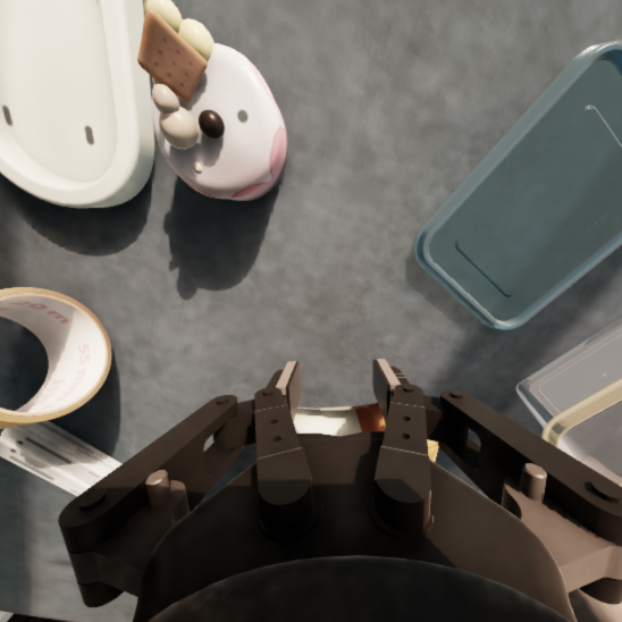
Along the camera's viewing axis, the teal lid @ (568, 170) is 14.5 centimeters out.
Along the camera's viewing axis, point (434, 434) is 9.8 centimeters out.
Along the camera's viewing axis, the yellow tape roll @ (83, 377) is 21.3 centimeters out.
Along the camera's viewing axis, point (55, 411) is 17.6 centimeters out.
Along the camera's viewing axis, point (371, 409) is 14.7 centimeters out.
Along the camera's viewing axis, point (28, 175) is 16.7 centimeters out.
